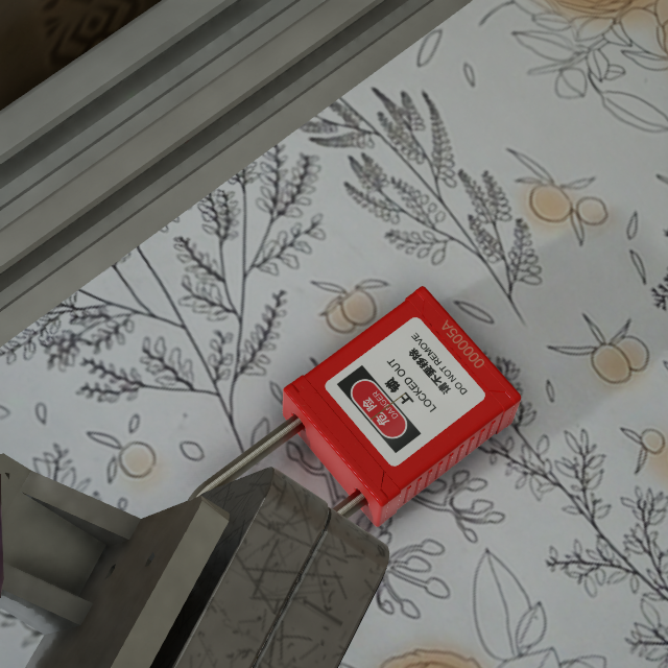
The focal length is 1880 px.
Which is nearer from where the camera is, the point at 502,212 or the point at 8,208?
the point at 502,212

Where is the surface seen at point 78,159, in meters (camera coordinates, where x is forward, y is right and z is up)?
(0.543, -0.074, 0.050)

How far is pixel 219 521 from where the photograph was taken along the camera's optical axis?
27.6cm

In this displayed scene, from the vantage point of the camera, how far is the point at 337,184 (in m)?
0.50

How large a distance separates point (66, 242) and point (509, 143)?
125mm

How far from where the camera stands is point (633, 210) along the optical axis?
19.87 inches

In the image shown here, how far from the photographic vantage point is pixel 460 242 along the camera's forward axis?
0.50m

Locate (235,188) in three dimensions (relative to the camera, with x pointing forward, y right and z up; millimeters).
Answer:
(503, -26, 39)

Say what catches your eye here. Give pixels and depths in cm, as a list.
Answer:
- red padlock (356, 416): 45.9 cm

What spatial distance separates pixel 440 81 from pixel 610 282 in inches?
2.89

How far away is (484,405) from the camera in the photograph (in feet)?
1.51

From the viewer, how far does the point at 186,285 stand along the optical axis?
492 millimetres

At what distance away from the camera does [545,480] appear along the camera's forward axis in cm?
47.6

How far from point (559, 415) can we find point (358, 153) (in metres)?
0.09

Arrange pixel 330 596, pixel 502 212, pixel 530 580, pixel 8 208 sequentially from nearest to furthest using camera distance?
pixel 330 596 → pixel 530 580 → pixel 502 212 → pixel 8 208

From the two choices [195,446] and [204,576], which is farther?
[195,446]

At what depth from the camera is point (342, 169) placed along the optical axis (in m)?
0.51

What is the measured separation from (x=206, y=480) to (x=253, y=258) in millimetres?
66
